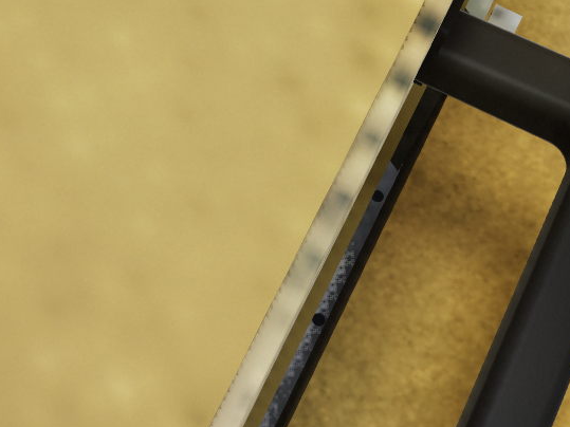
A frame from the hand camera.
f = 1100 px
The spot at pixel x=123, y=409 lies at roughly 0.273 m from the camera.
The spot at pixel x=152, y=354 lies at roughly 0.278 m from the camera.
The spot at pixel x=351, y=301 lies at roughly 0.507 m from the camera.
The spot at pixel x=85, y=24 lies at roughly 0.307 m from the camera.
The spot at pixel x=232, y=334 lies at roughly 0.282 m from the camera.
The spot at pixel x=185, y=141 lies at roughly 0.298 m from the camera.
